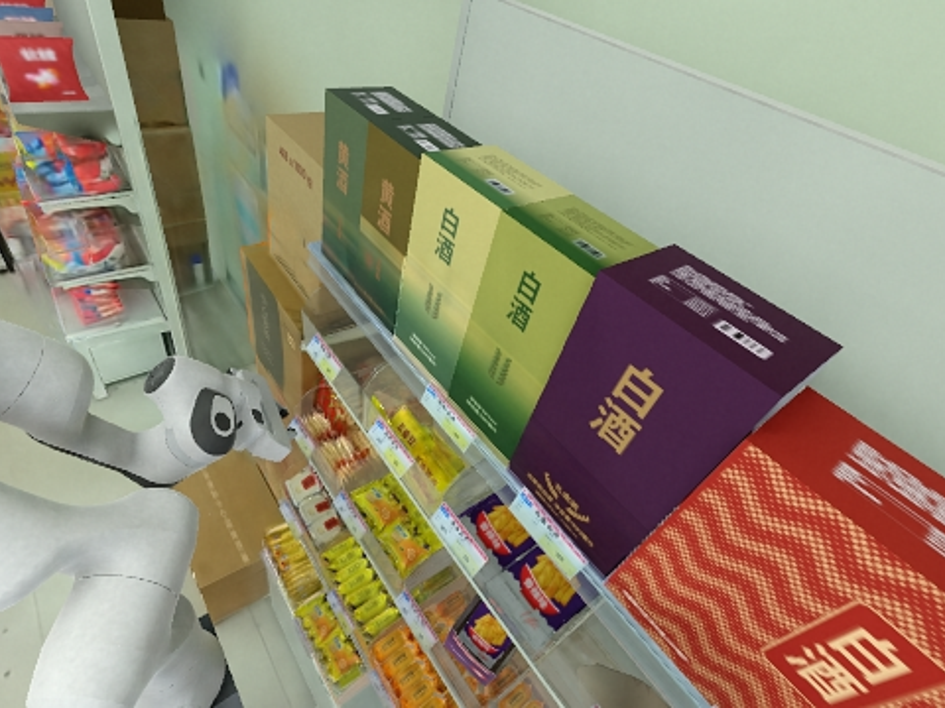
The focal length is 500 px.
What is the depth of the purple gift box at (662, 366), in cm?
51.7
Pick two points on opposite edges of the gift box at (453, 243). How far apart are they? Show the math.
Real size ≈ 30.7 cm
Edge pixels: (393, 341), (509, 153)
Size in pixels = √((509 − 393)² + (341 − 153)²) = 221 px
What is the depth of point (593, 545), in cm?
52.7
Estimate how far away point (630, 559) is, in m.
0.488
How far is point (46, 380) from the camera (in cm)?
57.2
